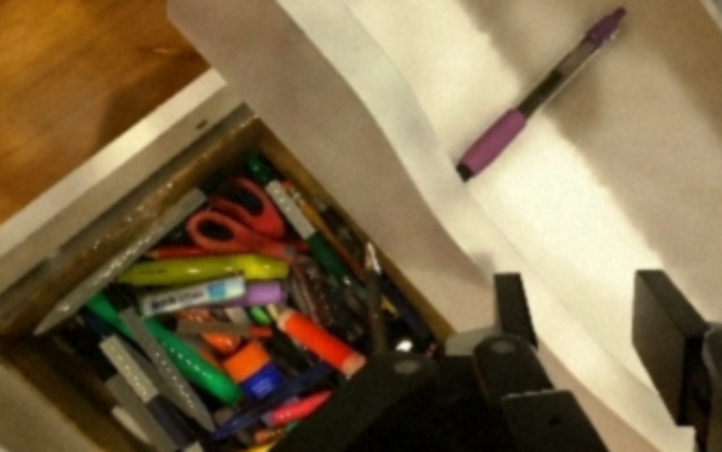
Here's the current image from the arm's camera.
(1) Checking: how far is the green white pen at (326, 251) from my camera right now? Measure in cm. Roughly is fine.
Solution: 46
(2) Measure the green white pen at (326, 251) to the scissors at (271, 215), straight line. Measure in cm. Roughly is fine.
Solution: 5
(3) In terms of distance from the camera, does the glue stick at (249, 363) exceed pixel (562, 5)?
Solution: yes
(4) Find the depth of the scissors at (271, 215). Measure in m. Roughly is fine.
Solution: 0.46
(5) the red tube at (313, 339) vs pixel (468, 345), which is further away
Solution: red tube at (313, 339)
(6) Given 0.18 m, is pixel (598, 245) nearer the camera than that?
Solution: no
